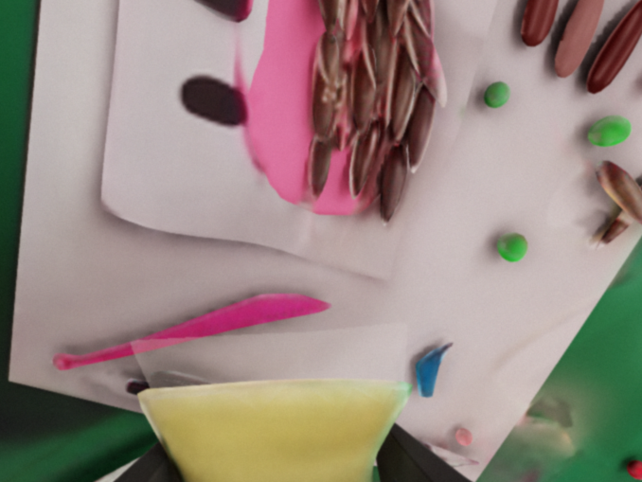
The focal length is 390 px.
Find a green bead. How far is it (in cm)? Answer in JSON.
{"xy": [511, 244], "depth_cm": 13.2}
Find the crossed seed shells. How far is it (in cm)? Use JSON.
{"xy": [629, 188], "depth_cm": 12.7}
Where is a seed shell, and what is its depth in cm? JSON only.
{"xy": [589, 16], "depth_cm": 11.1}
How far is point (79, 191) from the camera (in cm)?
12.9
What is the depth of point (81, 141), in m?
0.124
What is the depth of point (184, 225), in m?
0.123
